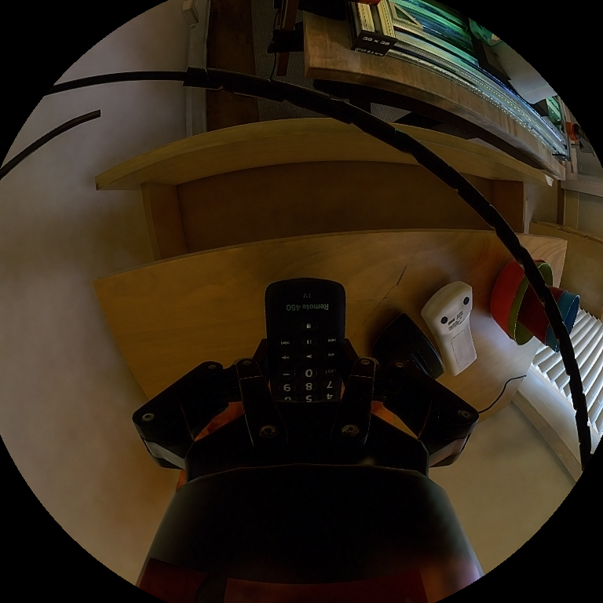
The spot at pixel column 123, row 246 and the spot at pixel column 327, row 133 differ in depth, and the closer of them is the spot at pixel column 327, row 133.
Between the spot at pixel column 144, row 224 and the pinkish red bowl at column 509, row 275, the nearer to the camera turns out to be the pinkish red bowl at column 509, row 275.
The green bowl at column 518, row 338 has a depth from the camera of 21.8 centimeters.
